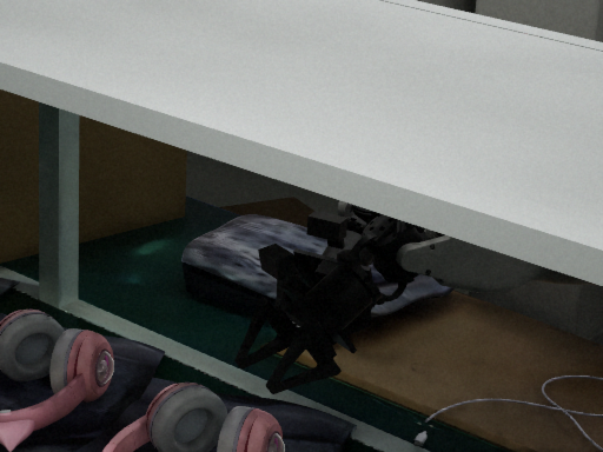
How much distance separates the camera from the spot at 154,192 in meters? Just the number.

2.41

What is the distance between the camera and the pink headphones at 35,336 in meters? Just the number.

1.88

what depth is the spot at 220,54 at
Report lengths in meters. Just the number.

1.42

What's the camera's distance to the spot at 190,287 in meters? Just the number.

2.17

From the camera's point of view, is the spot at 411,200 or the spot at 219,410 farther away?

spot at 219,410

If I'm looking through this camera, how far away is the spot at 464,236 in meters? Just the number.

1.07

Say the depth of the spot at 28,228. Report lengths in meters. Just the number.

2.26

